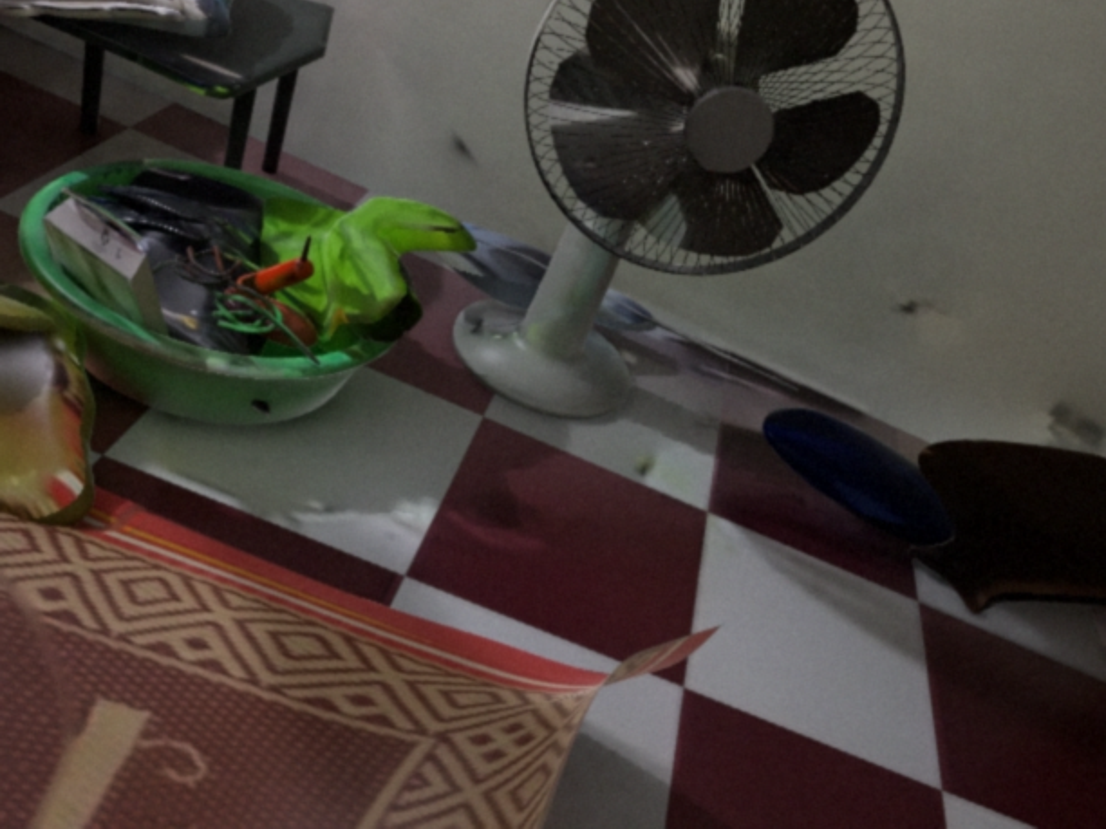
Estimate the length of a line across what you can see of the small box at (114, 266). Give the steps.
True size ≈ 13.5 cm
Opposite edges: (46, 215), (158, 299)
Apparent size = √((158 − 46)² + (299 − 215)²) = 140 px
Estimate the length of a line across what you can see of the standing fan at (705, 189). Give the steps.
True size ≈ 38.9 cm
Opposite edges: (527, 140), (834, 225)
Apparent size = √((834 − 527)² + (225 − 140)²) = 319 px
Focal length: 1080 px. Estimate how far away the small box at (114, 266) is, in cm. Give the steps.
Distance = focal length × true size ÷ apparent size = 1080 × 13.5 ÷ 140 = 104.1 cm
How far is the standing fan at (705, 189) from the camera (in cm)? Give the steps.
Distance = focal length × true size ÷ apparent size = 1080 × 38.9 ÷ 319 = 131.7 cm
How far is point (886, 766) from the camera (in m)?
1.179
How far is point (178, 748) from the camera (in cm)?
81.4
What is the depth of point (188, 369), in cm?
107.3
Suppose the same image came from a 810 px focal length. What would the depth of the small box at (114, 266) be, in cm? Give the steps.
Distance = focal length × true size ÷ apparent size = 810 × 13.5 ÷ 140 = 78.1 cm
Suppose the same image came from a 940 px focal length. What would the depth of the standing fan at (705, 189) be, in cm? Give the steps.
Distance = focal length × true size ÷ apparent size = 940 × 38.9 ÷ 319 = 114.6 cm
